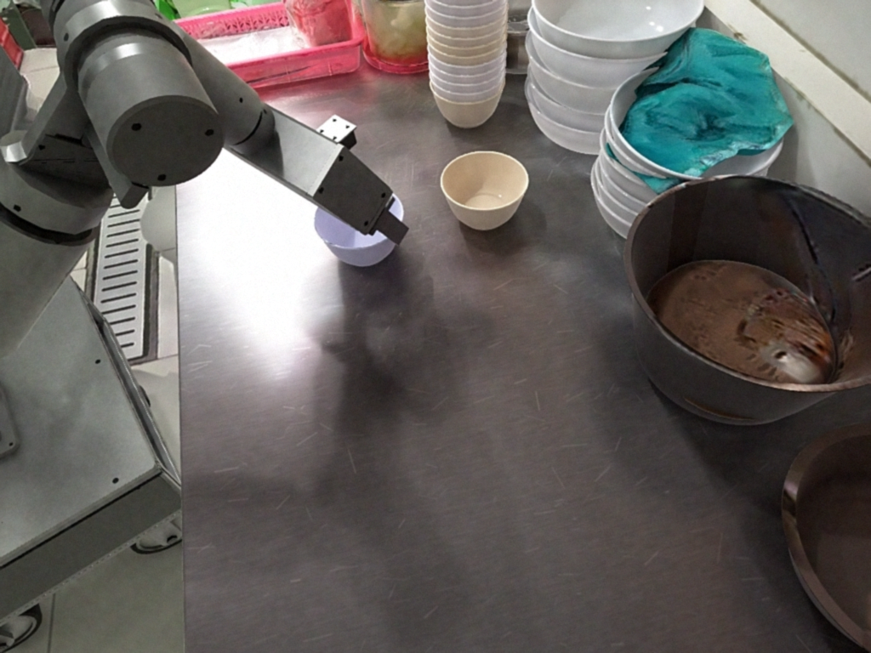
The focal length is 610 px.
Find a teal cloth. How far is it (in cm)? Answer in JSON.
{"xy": [703, 119], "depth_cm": 56.5}
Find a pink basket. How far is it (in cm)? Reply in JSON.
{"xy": [251, 68], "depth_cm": 81.7}
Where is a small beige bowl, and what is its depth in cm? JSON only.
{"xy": [458, 61], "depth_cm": 68.5}
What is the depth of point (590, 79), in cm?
62.5
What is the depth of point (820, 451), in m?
0.447
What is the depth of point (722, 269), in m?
0.545
